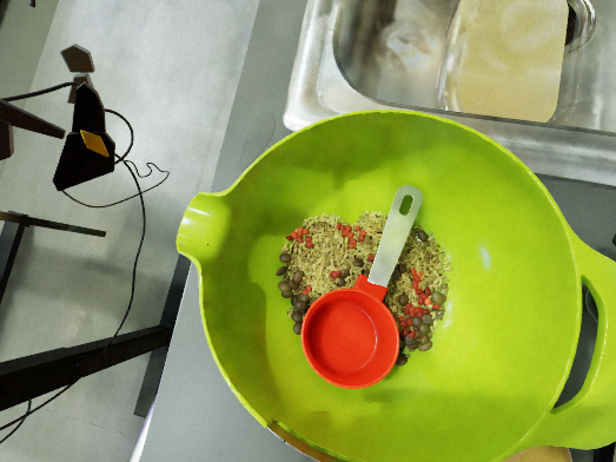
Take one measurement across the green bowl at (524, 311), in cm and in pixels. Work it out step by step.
Physical size ≈ 19.9 cm
Opposite edges: (207, 342), (596, 251)
Apparent size = √((596 - 207)² + (342 - 251)²) = 400 px
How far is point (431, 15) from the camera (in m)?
0.395
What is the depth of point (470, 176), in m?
0.181
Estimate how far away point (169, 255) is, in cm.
115.8
